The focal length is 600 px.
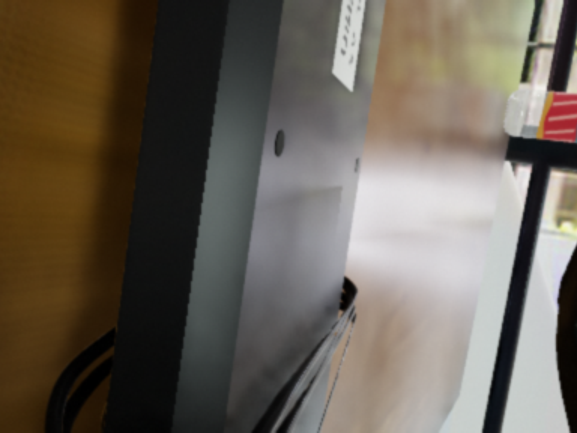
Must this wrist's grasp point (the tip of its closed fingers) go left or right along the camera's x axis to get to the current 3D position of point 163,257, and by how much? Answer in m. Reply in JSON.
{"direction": "left", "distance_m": 0.019}

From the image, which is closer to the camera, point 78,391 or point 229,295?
point 229,295

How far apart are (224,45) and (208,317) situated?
0.154 feet

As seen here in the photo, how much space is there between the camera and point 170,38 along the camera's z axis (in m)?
0.103

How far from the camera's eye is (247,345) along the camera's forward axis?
4.55 inches

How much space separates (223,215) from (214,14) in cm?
3.4

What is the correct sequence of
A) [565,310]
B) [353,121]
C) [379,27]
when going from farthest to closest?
[379,27], [353,121], [565,310]

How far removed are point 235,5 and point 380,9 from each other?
11.9 centimetres

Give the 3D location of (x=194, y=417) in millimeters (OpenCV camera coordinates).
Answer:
(-17, 36, 107)

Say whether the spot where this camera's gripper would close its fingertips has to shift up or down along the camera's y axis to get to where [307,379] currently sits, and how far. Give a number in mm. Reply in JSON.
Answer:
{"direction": "down", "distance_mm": 41}

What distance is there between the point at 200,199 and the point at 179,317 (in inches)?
0.83

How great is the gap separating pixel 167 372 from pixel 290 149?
50 millimetres

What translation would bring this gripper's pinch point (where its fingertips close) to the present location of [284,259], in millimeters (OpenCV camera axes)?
(2, 1, 37)

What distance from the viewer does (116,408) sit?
0.352 ft

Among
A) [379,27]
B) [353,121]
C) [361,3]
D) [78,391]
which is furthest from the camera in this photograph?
[379,27]

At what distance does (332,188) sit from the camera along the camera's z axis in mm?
172

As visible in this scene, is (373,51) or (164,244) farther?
(373,51)

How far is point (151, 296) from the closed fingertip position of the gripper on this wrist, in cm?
2.4

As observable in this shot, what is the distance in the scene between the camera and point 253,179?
0.106 meters

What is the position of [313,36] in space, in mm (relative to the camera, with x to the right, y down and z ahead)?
(5, -38, 126)

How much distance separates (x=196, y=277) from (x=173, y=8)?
0.046 meters

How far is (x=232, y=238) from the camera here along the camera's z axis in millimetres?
106

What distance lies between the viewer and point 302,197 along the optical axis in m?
0.139

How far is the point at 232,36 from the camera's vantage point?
0.102 m

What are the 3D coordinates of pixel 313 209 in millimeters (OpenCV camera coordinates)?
(6, -2, 151)

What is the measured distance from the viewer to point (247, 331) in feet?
0.375

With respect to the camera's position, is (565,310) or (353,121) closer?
(565,310)
